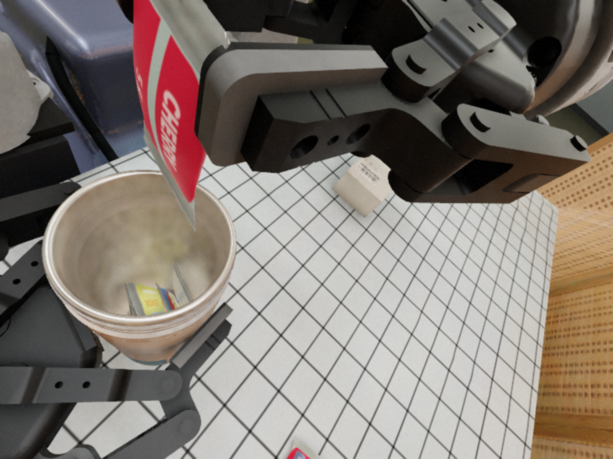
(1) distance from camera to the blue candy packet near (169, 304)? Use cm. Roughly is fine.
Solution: 19 centimetres
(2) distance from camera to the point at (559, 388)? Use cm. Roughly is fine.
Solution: 74 centimetres
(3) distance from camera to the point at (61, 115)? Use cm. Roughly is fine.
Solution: 36 centimetres
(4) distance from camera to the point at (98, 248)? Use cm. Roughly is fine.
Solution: 13 centimetres
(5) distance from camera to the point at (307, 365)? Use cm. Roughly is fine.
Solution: 35 centimetres
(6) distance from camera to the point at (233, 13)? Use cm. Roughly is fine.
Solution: 8 centimetres
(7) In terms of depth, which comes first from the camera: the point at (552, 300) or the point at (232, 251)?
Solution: the point at (232, 251)
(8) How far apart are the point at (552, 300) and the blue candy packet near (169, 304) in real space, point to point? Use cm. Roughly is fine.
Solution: 124 centimetres
